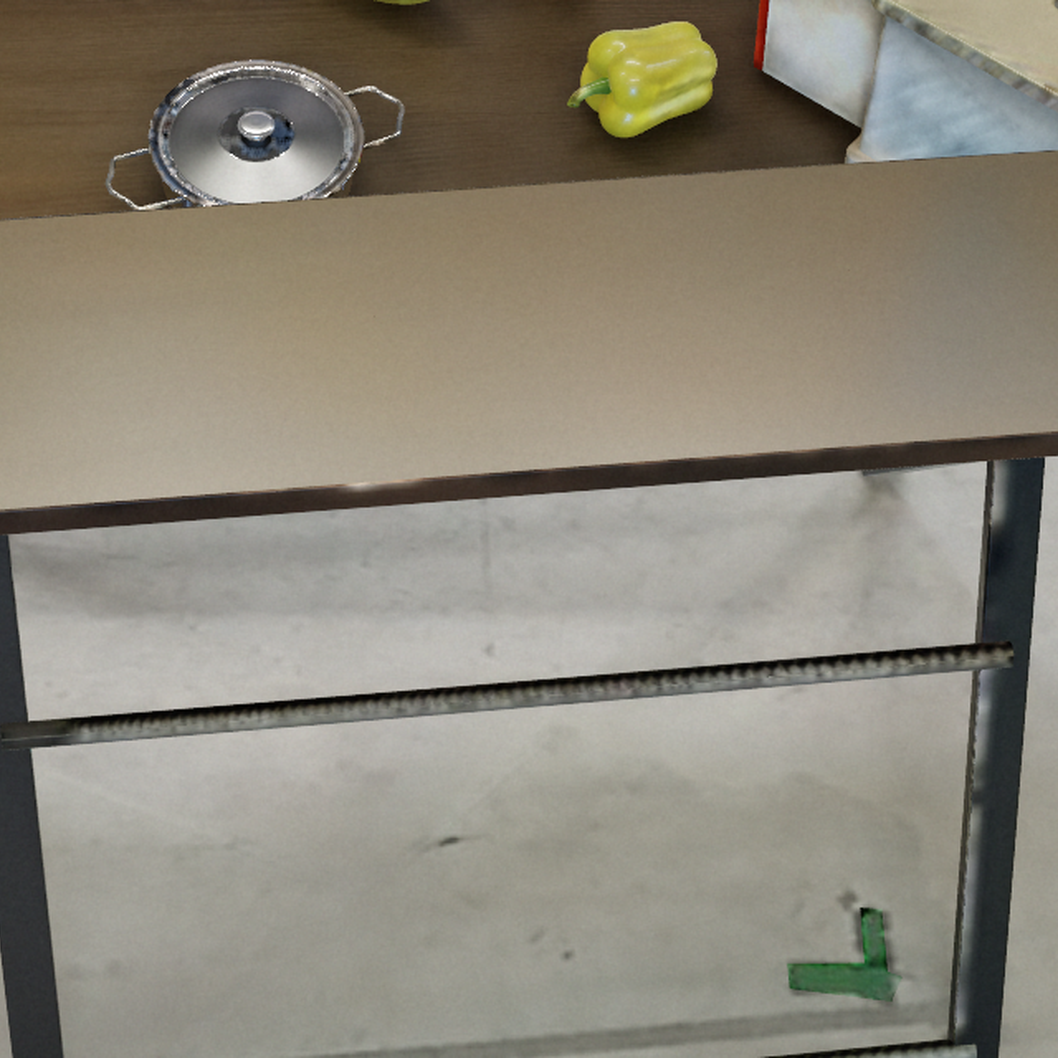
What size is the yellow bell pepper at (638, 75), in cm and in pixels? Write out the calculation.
Physical span ≈ 7.3 cm
Opposite edges: (569, 105), (709, 46)
Apparent span = √((709 - 569)² + (105 - 46)²) = 152 px
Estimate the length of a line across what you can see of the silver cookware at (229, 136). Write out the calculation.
Physical span ≈ 9.1 cm
Opposite edges: (159, 141), (353, 128)
Apparent span = √((353 - 159)² + (141 - 128)²) = 194 px
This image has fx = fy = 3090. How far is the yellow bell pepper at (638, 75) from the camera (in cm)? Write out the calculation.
Depth = focal length × physical span / apparent span = 3090 × 7.3 / 152 = 148.4 cm
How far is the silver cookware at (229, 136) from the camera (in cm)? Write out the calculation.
Depth = focal length × physical span / apparent span = 3090 × 9.1 / 194 = 144.9 cm
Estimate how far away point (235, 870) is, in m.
2.038
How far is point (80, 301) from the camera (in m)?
1.240
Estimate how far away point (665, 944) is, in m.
2.009
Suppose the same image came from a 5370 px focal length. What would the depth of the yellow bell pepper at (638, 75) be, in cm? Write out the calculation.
Depth = focal length × physical span / apparent span = 5370 × 7.3 / 152 = 257.9 cm
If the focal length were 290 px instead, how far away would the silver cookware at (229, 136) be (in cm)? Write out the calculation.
Depth = focal length × physical span / apparent span = 290 × 9.1 / 194 = 13.6 cm
